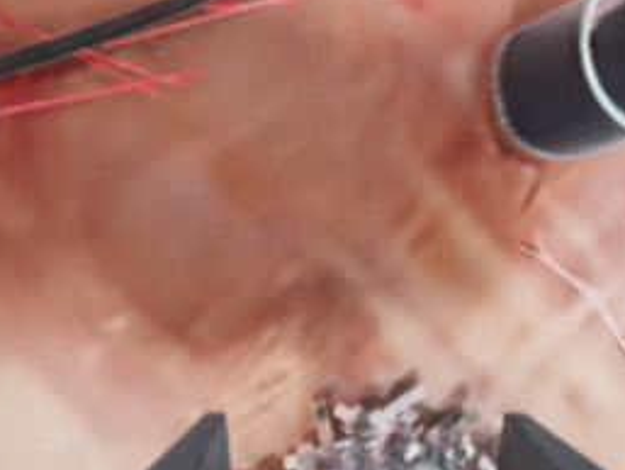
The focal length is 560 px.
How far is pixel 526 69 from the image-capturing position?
0.14m

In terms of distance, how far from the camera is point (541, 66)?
5.37 inches

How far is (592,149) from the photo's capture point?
15.0cm

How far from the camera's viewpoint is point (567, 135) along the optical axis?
142 mm

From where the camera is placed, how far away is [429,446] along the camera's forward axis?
14.8 centimetres

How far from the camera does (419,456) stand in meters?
0.15

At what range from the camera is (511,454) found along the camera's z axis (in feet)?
0.26

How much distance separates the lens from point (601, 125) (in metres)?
0.13
